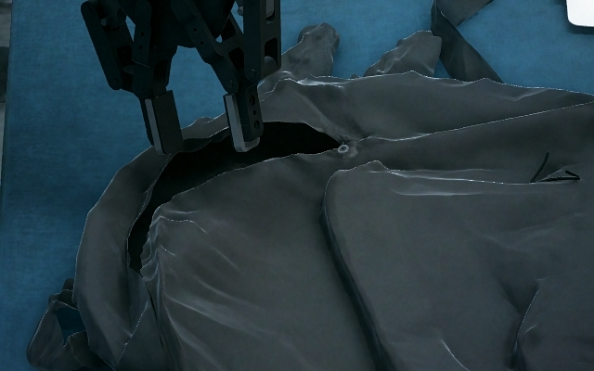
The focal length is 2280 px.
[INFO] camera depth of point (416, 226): 1.47 metres
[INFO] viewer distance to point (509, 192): 1.50 metres
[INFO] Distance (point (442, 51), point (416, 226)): 0.19 metres
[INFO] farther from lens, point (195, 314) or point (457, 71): Point (457, 71)
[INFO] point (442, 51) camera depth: 1.62 metres
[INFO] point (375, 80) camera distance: 1.56 metres
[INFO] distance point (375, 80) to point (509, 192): 0.13 metres
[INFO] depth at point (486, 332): 1.43 metres
